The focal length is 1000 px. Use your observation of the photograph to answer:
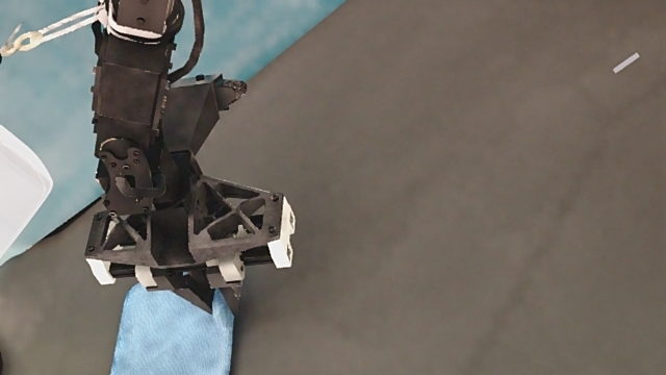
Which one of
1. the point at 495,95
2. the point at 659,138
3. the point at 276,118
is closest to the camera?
the point at 659,138

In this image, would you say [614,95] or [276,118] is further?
[276,118]

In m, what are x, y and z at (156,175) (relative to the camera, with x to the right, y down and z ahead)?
(-0.119, -0.008, 0.674)

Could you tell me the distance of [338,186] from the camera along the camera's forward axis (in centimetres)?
81.3

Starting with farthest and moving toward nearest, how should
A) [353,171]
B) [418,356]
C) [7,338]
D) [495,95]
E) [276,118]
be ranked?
[7,338] → [276,118] → [353,171] → [495,95] → [418,356]

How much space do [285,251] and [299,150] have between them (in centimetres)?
17.1

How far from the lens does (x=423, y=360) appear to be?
2.143ft

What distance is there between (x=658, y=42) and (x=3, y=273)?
758mm

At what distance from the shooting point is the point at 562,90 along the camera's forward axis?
0.69 meters

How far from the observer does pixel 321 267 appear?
776 millimetres

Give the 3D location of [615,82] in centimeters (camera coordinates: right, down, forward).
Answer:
(18.7, -6.9, 66.3)

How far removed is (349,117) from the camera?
0.85 meters

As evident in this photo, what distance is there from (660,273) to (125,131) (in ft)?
1.09

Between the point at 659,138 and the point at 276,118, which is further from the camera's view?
the point at 276,118

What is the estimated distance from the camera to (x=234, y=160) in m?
0.95

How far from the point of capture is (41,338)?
1030 mm

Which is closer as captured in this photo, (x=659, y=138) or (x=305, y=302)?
(x=659, y=138)

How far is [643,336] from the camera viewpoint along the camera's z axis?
55.1 centimetres

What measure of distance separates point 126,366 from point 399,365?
0.31 m

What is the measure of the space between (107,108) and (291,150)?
32.0 centimetres

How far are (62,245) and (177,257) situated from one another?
42.4 centimetres

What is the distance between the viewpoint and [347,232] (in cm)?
77.5

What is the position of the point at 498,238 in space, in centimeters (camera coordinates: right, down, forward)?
(11.0, 3.3, 66.3)
